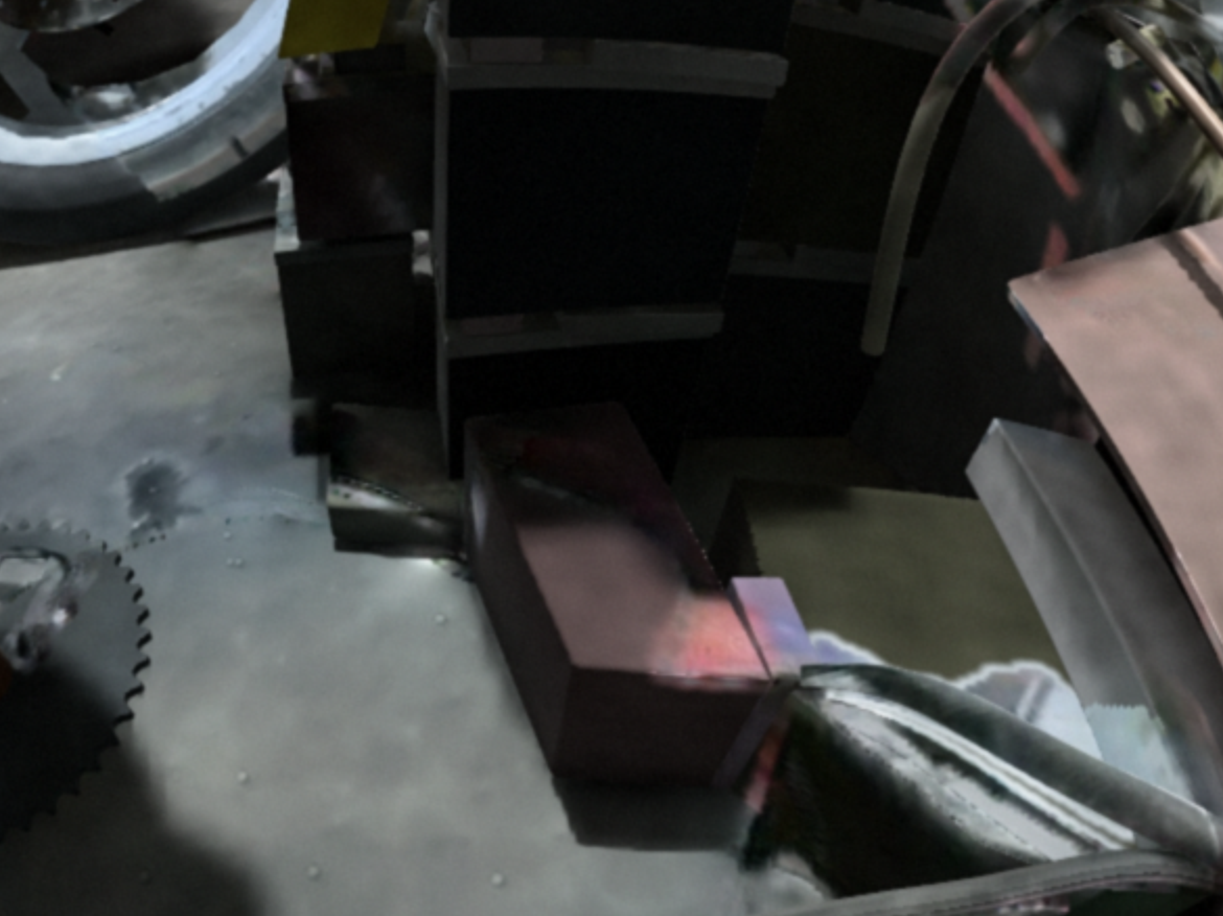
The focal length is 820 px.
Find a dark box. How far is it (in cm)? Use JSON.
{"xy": [596, 597], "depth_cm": 23.6}
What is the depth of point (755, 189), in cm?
29.1
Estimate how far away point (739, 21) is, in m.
0.207
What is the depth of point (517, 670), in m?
0.288
